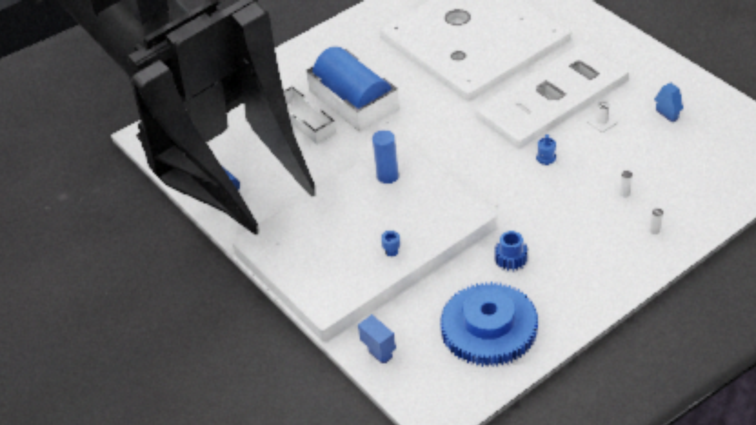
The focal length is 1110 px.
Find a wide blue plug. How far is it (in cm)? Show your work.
Location: (371, 336)
Edge pixels: (364, 319), (392, 358)
Apparent size = sqrt((392 - 364)^2 + (358 - 319)^2) = 48 px
Actual size ≈ 3.1 cm
Distance = focal length * actual size / apparent size = 1110 * 3.1 / 48 = 71.7 cm
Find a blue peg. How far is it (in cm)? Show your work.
Location: (389, 168)
Edge pixels: (382, 131), (388, 183)
Apparent size = sqrt((388 - 382)^2 + (183 - 131)^2) = 52 px
Actual size ≈ 3.8 cm
Distance = focal length * actual size / apparent size = 1110 * 3.8 / 52 = 81.1 cm
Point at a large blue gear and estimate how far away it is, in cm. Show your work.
Location: (478, 333)
Edge pixels: (440, 324), (537, 324)
Apparent size = 537 - 440 = 97 px
Actual size ≈ 6.2 cm
Distance = focal length * actual size / apparent size = 1110 * 6.2 / 97 = 70.9 cm
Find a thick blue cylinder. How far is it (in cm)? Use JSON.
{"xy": [328, 66], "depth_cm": 84.3}
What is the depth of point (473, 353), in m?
0.69
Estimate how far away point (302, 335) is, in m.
0.73
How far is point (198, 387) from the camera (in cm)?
70.8
